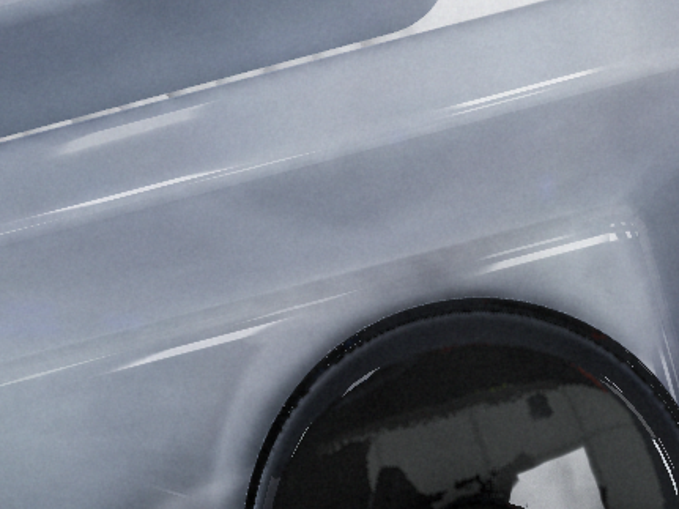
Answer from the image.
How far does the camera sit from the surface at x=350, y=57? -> 8.1 cm
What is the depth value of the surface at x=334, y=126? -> 8.1 cm
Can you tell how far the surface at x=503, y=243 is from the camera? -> 14.0 cm
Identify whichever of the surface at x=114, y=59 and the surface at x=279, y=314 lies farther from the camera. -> The surface at x=279, y=314
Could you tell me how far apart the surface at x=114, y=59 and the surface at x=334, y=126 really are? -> 2.8 cm
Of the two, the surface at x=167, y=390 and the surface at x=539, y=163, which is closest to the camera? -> The surface at x=539, y=163
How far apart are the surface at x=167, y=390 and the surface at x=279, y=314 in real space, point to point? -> 3.7 cm
